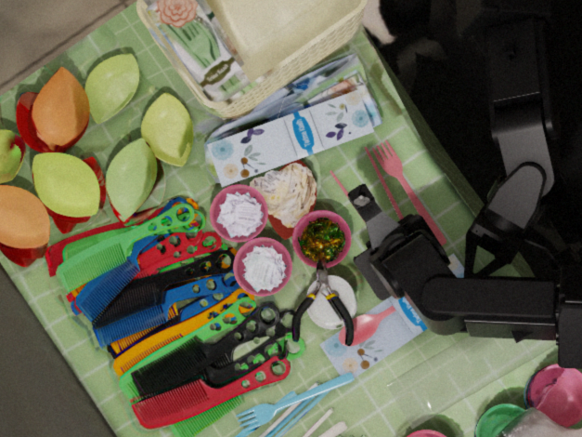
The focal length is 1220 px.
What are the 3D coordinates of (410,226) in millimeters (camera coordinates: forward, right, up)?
(1522, 149, -10)

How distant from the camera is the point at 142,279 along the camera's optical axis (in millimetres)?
1627

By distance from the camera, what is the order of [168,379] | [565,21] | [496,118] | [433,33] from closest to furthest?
1. [496,118]
2. [168,379]
3. [565,21]
4. [433,33]

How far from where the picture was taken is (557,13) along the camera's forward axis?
180.6cm

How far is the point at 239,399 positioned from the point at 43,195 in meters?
0.376

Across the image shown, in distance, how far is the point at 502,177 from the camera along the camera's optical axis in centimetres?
154.7

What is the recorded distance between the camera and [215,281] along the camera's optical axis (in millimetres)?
1625

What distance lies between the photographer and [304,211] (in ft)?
5.302

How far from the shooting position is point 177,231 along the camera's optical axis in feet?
5.353

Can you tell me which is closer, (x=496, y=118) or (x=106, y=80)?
(x=496, y=118)

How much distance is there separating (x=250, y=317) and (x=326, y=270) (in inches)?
4.98

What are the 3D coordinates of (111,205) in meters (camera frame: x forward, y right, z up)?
(1.645, -0.241, 0.018)

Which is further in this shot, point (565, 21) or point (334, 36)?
point (565, 21)

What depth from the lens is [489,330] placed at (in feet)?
4.582

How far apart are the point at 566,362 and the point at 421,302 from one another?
0.174m

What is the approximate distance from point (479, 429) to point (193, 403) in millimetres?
372

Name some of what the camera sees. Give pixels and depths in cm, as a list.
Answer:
- blue comb [108, 285]: 162.5 cm
- orange comb [137, 354]: 161.5 cm
- green comb [189, 428]: 159.6 cm

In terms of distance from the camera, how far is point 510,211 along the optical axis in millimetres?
1515
